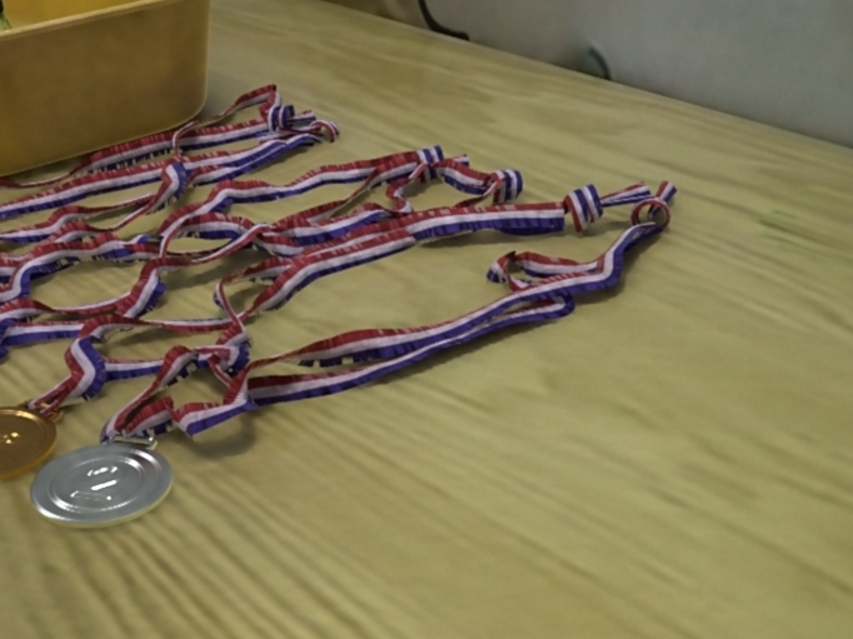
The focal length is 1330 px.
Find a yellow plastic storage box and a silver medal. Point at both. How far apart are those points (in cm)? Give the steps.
Yellow plastic storage box: pixel (34, 104), depth ~ 54.2 cm
Silver medal: pixel (78, 487), depth ~ 35.4 cm
Difference across the image ~ 15.2 cm
Depth difference = 54.2 - 35.4 = 18.8 cm
Total distance = sqrt(difference across the image**2 + depth difference**2) = sqrt(15.2**2 + 18.8**2) = 24.2 cm
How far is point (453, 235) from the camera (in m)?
0.487
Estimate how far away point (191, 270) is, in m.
0.472
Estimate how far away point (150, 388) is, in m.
0.392
